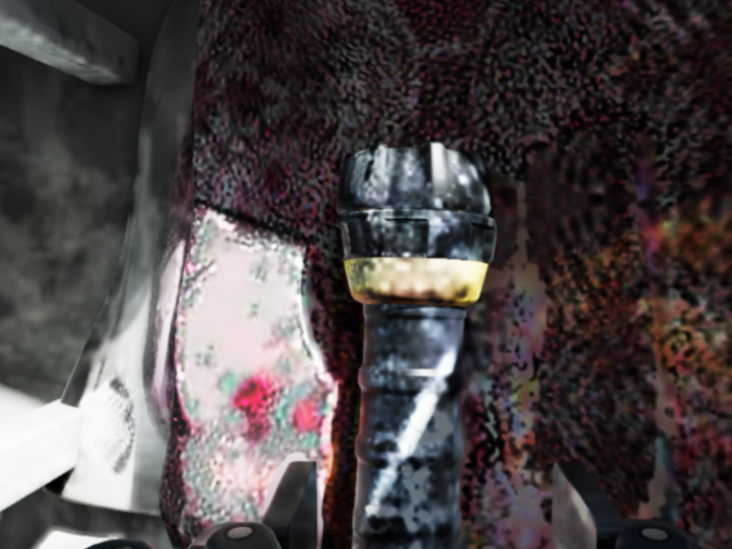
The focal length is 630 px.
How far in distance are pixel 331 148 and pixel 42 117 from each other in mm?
239

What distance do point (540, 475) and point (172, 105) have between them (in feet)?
0.905

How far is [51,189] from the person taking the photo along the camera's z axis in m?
0.422

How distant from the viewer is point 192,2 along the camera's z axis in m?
0.399

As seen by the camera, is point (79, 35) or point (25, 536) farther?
point (25, 536)

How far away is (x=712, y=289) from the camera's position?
236mm

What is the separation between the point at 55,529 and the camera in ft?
1.322

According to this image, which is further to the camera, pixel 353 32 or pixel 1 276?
pixel 1 276

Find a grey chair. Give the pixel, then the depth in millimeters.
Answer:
(37, 26), 326 millimeters

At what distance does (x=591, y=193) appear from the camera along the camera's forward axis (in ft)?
0.958

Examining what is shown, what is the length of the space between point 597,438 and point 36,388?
372 mm

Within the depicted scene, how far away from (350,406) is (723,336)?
0.153 metres

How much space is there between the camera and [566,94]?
29.0 cm

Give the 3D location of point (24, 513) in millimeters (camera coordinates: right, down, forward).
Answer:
(-216, 151, 412)

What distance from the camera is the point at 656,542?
0.104 metres

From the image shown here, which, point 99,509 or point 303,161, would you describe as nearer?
point 303,161

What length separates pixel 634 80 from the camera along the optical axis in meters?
0.272

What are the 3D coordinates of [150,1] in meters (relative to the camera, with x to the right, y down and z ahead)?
(-0.143, -0.182, 0.432)
